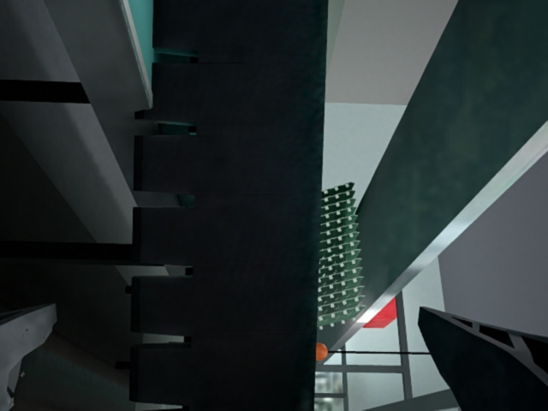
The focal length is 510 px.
Say how far the tool tip is from pixel x=211, y=11.
A) 1.6 inches
B) 4.3 inches
C) 1.0 inches
D) 2.6 inches
D
Which way is pixel x=162, y=2, left or right of the gripper jaws?
A) right
B) left
B
what depth is pixel x=162, y=2 at
A) 2.6 inches
B) 4.2 inches
B
How long is a straight line from the fingertips to pixel x=117, y=128?
A) 3.4 inches
B) 2.0 inches
C) 1.1 inches
B
